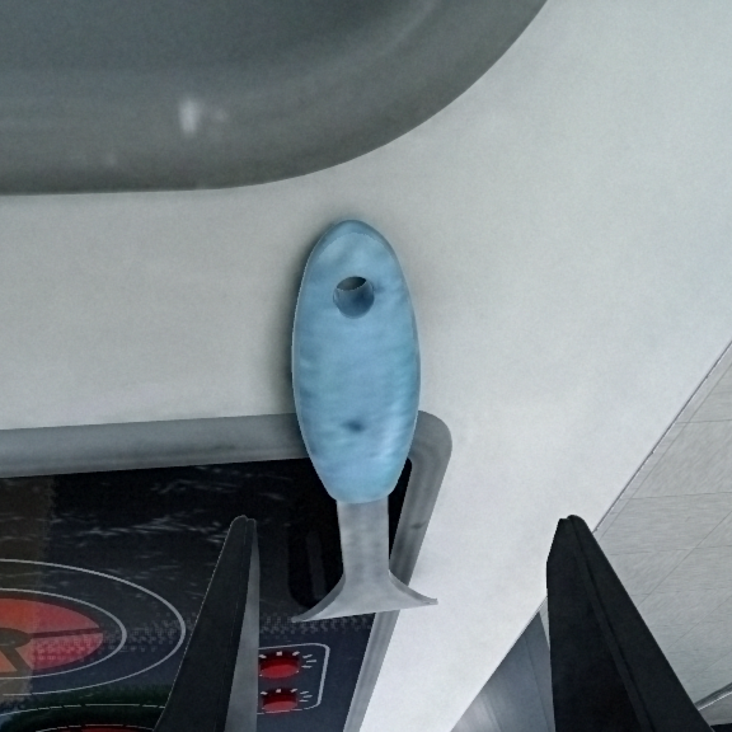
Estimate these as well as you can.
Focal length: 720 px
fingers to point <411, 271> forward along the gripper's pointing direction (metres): 0.025
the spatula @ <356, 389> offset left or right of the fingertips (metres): left: 0.007
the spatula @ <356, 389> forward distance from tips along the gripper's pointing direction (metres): 0.016
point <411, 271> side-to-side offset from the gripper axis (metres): right: 0.001
